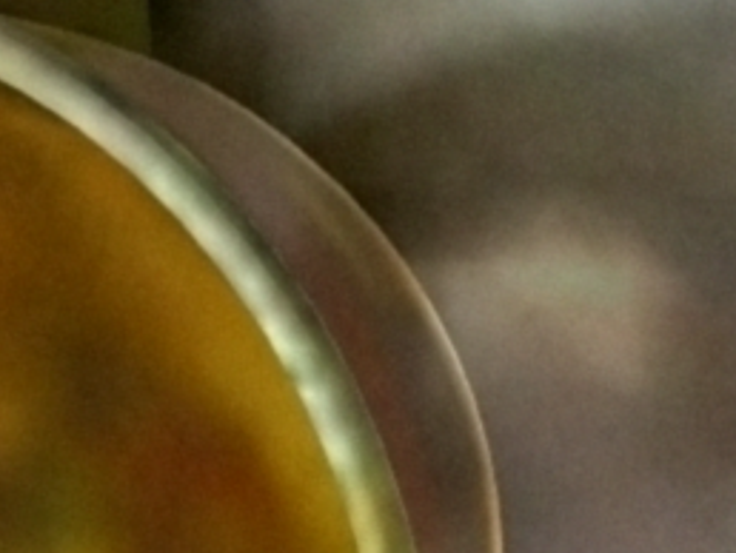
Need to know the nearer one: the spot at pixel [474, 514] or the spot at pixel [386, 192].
The spot at pixel [474, 514]
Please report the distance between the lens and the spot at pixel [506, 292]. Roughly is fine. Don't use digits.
Fourteen centimetres
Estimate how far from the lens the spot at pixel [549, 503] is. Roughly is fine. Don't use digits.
Fourteen centimetres
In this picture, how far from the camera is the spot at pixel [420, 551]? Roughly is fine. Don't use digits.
Ten centimetres
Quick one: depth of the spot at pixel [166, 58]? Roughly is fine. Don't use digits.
Fifteen centimetres
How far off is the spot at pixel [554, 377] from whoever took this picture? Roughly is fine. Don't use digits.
Fourteen centimetres
